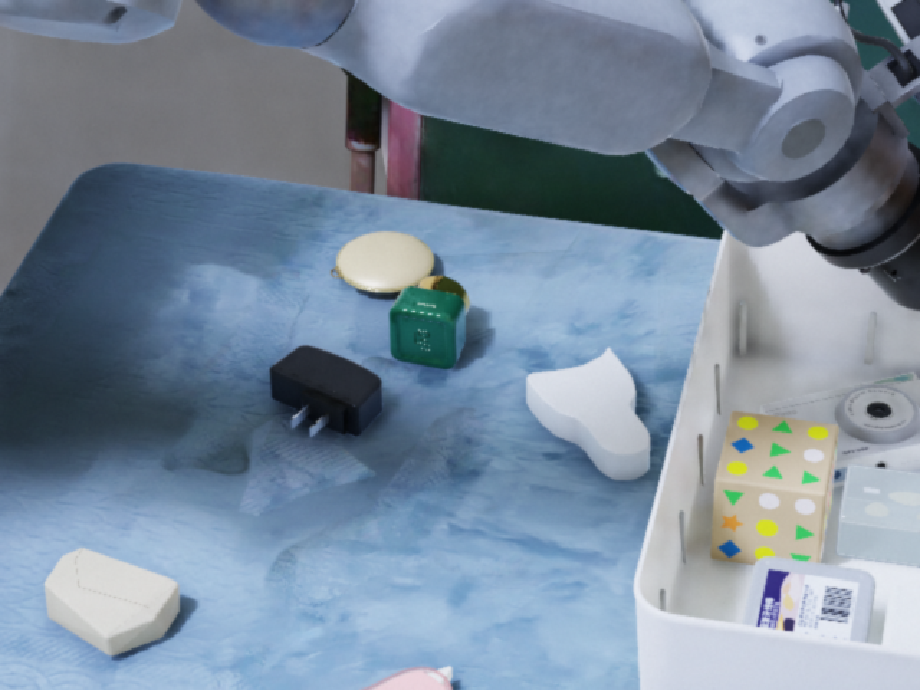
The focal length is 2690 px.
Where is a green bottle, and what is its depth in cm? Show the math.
Pixel: (420, 332)
Edge pixels: (389, 320), (465, 334)
Size in the image = √((465 − 389)² + (334 − 320)²) = 77 px
Physical size ≈ 4.5 cm
Depth = focal length × physical size / size in the image = 2690 × 4.5 / 77 = 157.2 cm
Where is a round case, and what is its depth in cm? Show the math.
Pixel: (404, 259)
Edge pixels: (336, 262), (433, 262)
Size in the image = 433 − 336 = 97 px
Physical size ≈ 5.7 cm
Depth = focal length × physical size / size in the image = 2690 × 5.7 / 97 = 158.1 cm
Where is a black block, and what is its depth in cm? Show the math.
Pixel: (319, 393)
Edge pixels: (270, 391), (382, 391)
Size in the image = 382 − 270 = 112 px
Physical size ≈ 6.4 cm
Depth = focal length × physical size / size in the image = 2690 × 6.4 / 112 = 153.7 cm
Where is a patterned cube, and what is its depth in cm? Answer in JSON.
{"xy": [771, 467], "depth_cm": 134.8}
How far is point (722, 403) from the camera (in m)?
1.471
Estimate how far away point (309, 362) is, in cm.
147.3
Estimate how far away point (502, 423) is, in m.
1.468
